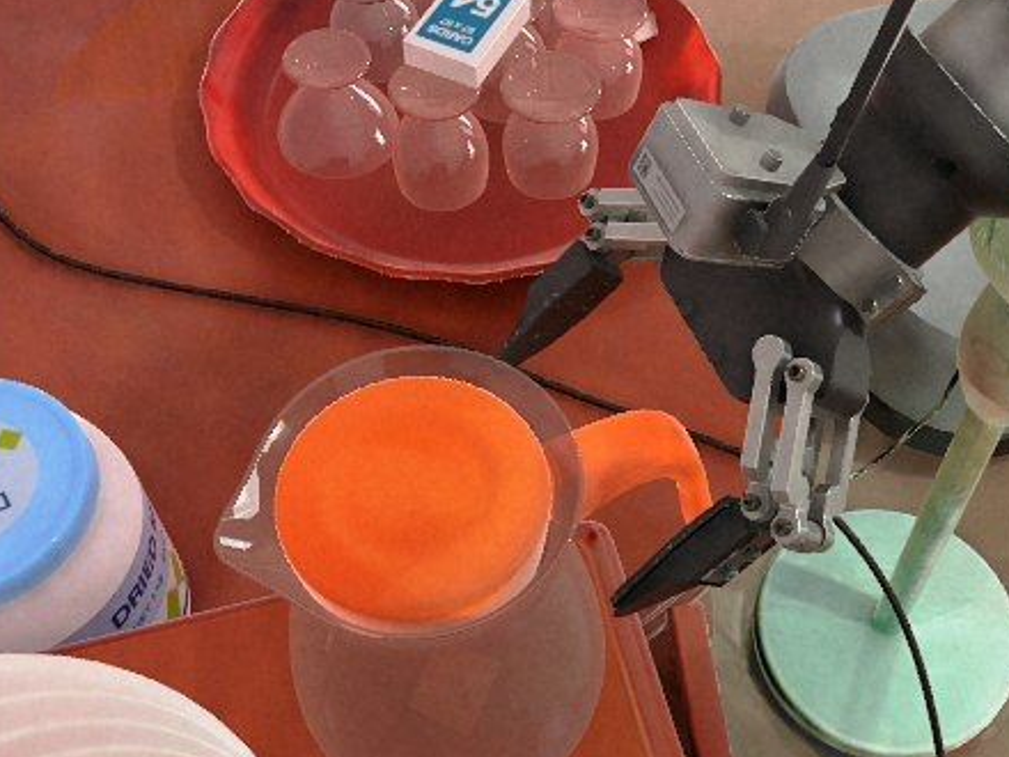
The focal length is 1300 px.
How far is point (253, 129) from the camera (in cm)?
92.3
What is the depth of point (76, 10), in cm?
100.1
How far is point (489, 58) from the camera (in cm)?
83.8
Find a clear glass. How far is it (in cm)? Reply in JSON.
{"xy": [441, 125], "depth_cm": 85.2}
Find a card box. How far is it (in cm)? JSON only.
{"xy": [452, 47], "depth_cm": 83.2}
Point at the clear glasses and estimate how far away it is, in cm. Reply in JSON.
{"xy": [331, 60], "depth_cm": 87.4}
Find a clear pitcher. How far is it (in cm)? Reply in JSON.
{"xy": [475, 748], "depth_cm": 46.2}
